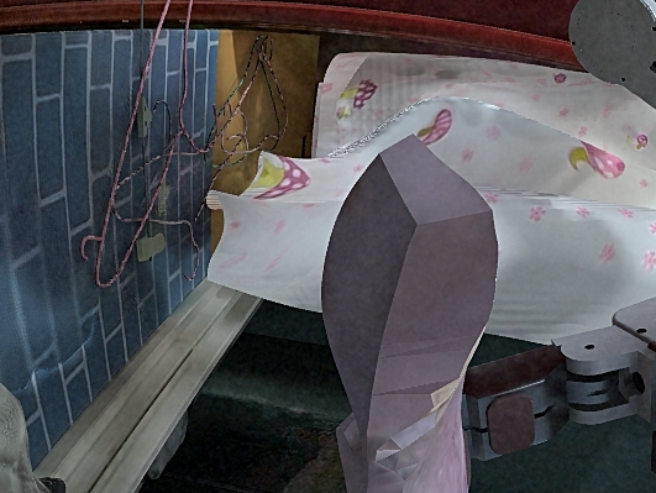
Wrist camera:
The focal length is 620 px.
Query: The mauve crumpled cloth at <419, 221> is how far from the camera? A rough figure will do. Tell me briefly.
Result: It's 5 inches away.
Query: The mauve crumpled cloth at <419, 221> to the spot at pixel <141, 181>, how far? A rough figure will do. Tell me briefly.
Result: Somewhere around 20 inches.
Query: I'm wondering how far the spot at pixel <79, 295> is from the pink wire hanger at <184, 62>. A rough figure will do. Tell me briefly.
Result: Estimated: 11 inches.
